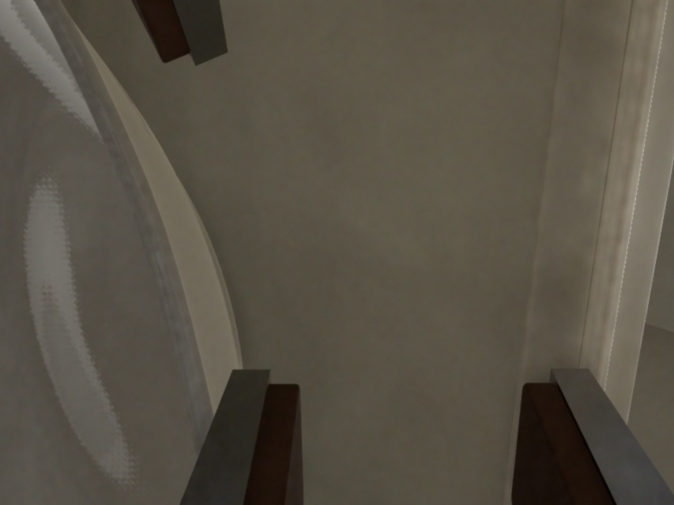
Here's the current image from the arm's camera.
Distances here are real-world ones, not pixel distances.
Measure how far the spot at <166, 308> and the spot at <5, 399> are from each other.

15.9 centimeters

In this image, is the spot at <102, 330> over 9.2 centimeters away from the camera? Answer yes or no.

Yes

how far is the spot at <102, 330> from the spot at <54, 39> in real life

7.3 centimeters

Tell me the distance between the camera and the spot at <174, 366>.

15.4 centimeters

